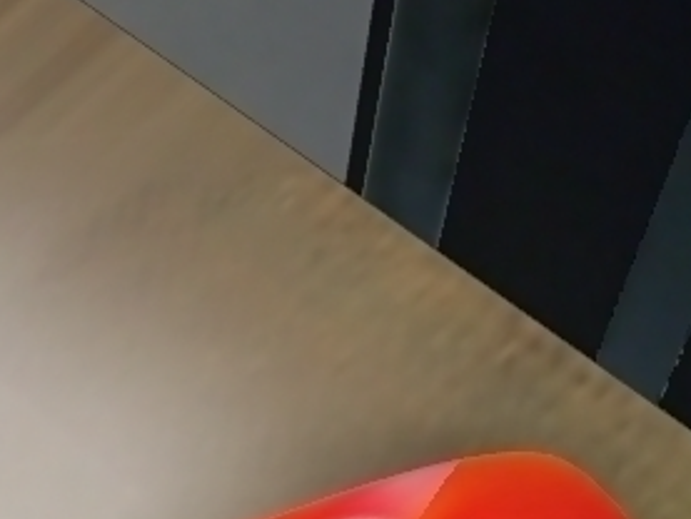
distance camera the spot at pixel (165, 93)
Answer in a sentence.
The spot at pixel (165, 93) is at a depth of 11.8 in.
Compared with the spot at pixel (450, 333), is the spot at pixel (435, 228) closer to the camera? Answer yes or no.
no
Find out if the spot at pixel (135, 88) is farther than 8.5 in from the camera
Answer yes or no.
yes
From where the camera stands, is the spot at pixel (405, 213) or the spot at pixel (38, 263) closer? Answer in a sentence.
Between the spot at pixel (405, 213) and the spot at pixel (38, 263), the lens is nearest to the spot at pixel (38, 263).
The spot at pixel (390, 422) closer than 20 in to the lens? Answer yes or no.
yes
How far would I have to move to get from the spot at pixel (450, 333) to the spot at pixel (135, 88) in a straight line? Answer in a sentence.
In the real scene, the spot at pixel (450, 333) and the spot at pixel (135, 88) are separated by 2.3 in, point to point.
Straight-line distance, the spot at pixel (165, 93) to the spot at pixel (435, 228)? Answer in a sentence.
Taking depth into account, the spot at pixel (165, 93) and the spot at pixel (435, 228) are 19.8 in apart.
